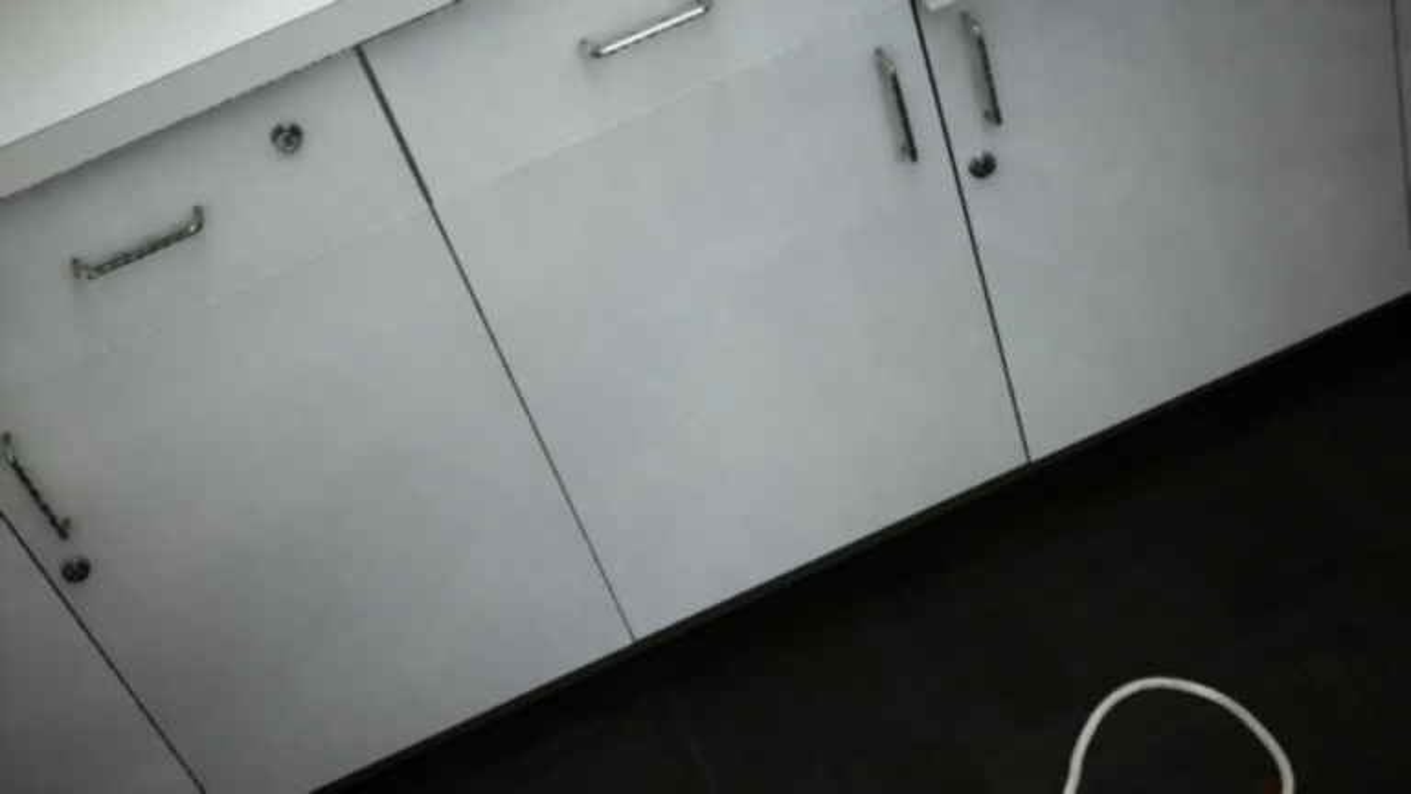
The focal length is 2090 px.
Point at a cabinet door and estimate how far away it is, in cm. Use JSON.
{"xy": [697, 396], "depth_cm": 188.2}
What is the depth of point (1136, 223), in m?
1.93
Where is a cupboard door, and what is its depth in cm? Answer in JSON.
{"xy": [324, 438], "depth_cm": 178.0}
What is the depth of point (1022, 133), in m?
1.83
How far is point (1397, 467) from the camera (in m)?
2.06
